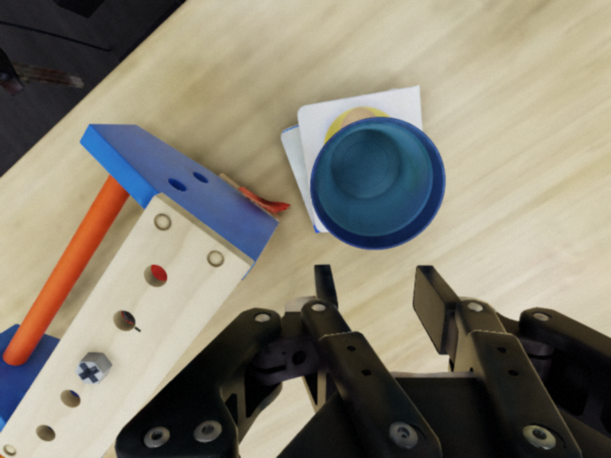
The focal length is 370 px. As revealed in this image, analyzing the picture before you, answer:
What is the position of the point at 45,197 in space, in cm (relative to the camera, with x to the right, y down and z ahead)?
(-24.4, -3.0, 35.2)

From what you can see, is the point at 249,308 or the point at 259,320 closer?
the point at 259,320

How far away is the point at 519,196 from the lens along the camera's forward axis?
0.314 metres

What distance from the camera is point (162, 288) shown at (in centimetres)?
23.2

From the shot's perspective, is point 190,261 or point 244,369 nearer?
point 244,369

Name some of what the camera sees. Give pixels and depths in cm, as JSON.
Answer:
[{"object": "short dark blue cup", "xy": [396, 178], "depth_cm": 28.4}, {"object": "grey bolt", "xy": [88, 372], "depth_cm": 25.1}]

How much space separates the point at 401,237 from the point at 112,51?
1172 millimetres

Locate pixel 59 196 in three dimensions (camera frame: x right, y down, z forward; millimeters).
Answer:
(-230, -31, 350)

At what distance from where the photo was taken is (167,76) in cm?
31.2

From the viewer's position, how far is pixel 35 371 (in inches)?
13.03

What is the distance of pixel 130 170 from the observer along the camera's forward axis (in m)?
0.231

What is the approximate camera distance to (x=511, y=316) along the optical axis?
13.53 inches

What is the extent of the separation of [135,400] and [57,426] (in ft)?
0.223

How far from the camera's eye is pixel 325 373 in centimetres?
9.8

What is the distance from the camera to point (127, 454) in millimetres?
71

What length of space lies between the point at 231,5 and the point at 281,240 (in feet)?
0.640

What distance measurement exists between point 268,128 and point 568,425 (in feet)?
0.928

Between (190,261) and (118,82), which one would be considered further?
(118,82)
